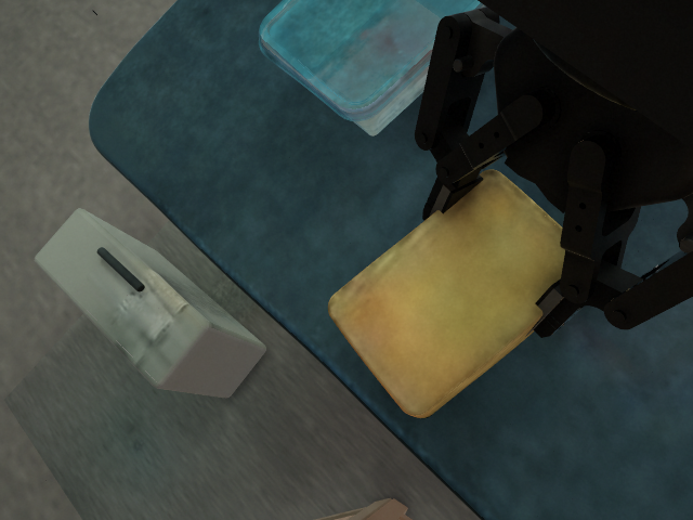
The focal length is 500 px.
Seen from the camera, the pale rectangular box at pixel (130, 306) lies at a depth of 0.90 m.
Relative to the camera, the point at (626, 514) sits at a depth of 0.26 m.
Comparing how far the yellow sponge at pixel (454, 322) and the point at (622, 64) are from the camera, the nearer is the point at (622, 64).
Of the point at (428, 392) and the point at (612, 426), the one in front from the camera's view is the point at (428, 392).
